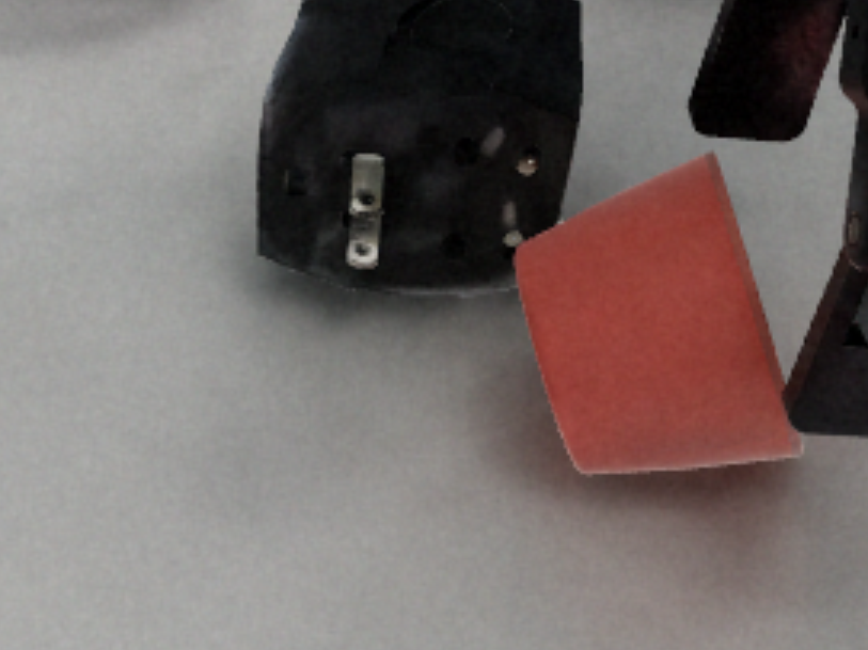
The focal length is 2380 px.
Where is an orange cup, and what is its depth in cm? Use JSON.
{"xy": [687, 382], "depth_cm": 41.9}
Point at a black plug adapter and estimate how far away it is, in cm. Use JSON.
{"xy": [389, 72], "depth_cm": 48.1}
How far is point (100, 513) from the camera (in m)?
0.469
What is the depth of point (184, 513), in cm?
46.5
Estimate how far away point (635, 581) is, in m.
0.430
